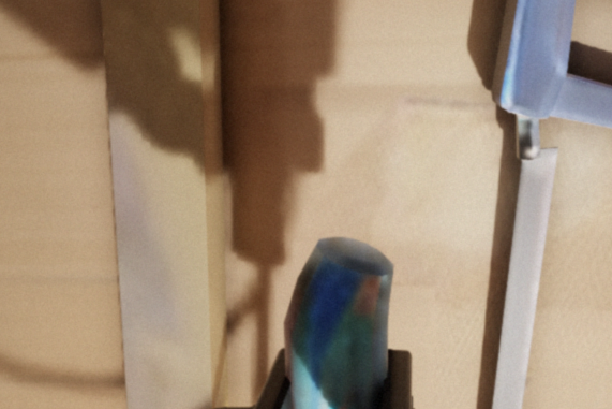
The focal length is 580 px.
Please state the horizontal and vertical adjustment that aligns the gripper's axis with the long tan bar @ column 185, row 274. Measure in cm. left 6.2, then up 1.5
how far do I still have to push forward to be even with the long tan bar
Measure in cm. 4.9
